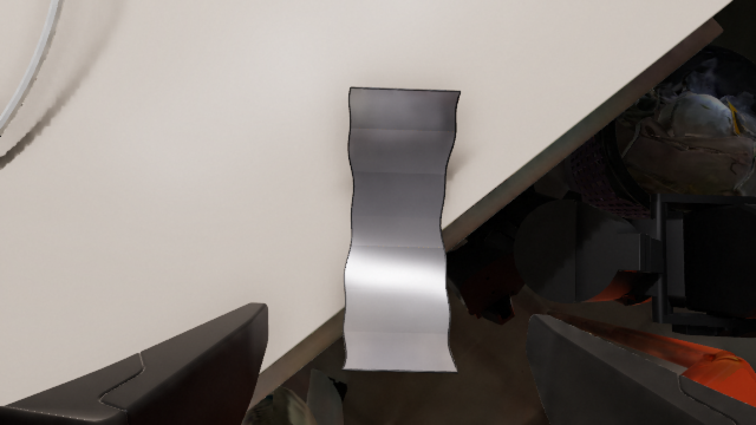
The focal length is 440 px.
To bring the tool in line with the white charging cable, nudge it left.
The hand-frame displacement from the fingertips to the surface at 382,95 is 0.4 cm left, 5.6 cm up and 2.5 cm forward.
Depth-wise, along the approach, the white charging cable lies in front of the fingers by 3.9 cm.
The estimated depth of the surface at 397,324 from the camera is 12.1 cm.
